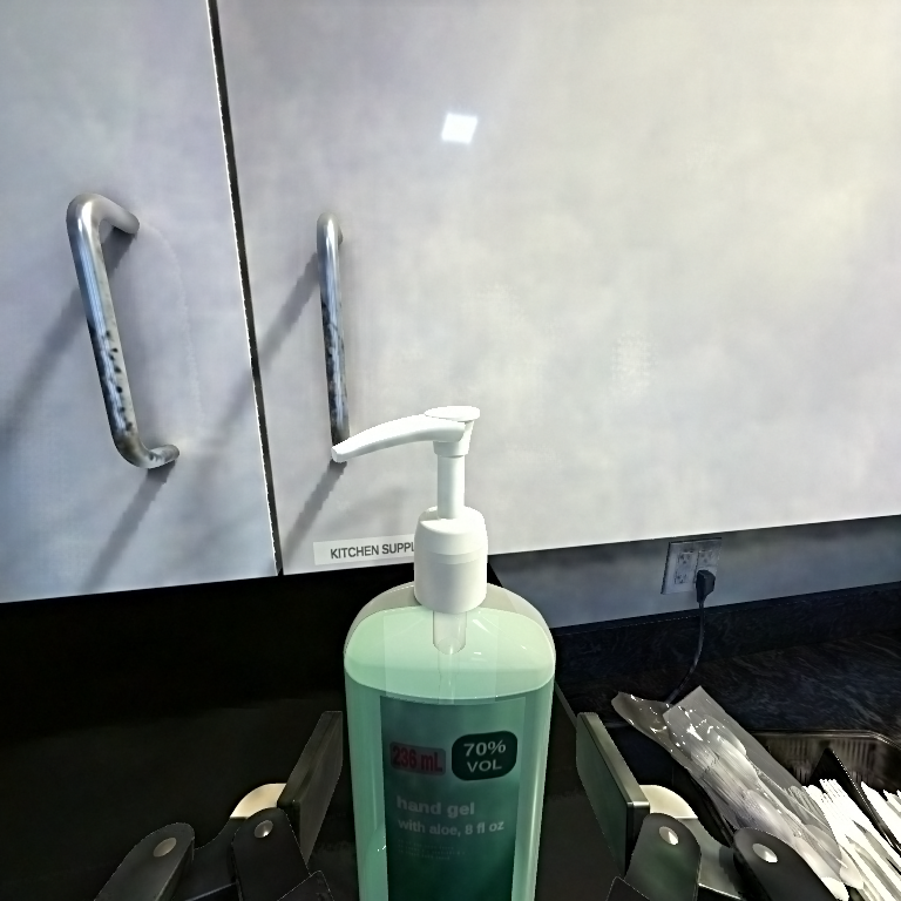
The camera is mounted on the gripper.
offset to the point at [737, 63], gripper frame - 0.146 meters to the right, 0.307 meters up, 0.027 meters forward
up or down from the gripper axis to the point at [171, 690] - Down
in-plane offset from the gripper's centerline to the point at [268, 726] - 0.119 meters to the left, 0.067 meters down
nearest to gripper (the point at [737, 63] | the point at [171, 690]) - The point at [171, 690]
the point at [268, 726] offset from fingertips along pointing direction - 0.083 meters
